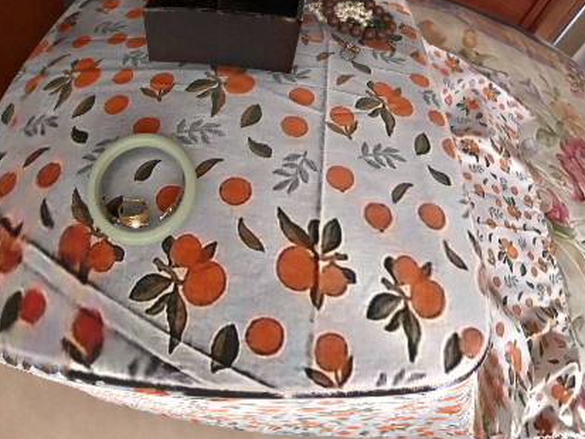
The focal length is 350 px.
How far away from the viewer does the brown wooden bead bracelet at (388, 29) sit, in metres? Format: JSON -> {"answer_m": 0.340}
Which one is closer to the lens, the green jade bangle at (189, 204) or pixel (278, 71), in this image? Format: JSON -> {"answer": "green jade bangle at (189, 204)"}
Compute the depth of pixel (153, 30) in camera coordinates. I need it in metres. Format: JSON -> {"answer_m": 0.249}
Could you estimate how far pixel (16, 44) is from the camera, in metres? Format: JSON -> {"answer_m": 0.602}
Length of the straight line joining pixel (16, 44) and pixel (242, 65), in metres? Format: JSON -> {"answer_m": 0.781}
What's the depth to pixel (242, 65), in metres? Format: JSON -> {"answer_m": 0.286}
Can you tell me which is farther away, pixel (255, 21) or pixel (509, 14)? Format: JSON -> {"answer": "pixel (509, 14)"}
